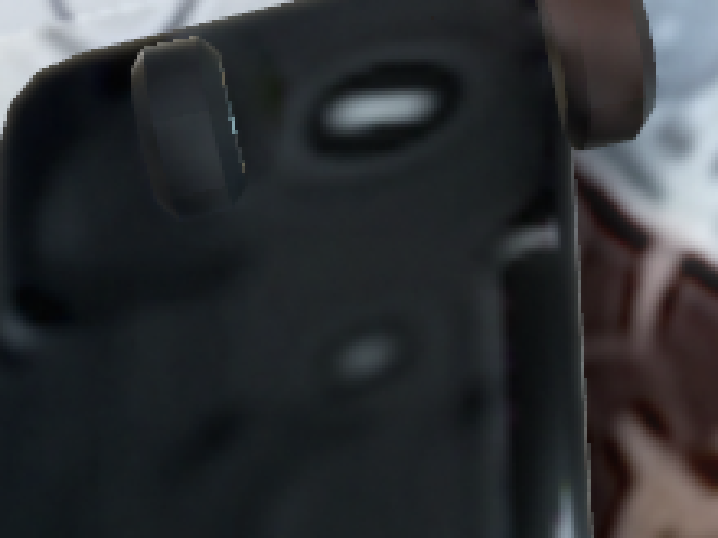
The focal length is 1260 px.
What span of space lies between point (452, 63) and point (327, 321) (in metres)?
0.032

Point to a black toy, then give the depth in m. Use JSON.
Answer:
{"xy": [376, 275], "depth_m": 0.138}

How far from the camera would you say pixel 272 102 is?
13.9cm

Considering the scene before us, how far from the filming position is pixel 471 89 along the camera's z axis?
0.139m

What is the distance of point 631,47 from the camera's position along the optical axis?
13.4 cm

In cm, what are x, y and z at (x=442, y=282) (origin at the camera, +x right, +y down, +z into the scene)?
(0.9, 0.1, 13.8)

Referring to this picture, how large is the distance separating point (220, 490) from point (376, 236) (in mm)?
32

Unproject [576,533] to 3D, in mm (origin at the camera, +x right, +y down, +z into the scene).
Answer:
(24, 29, 138)

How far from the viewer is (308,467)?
136mm

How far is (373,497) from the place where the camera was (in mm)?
136

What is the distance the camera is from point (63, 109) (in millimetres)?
139

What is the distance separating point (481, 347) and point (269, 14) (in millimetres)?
44

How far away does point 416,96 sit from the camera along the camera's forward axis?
5.49 inches

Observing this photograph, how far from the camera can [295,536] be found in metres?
0.135

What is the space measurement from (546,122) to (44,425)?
64 mm
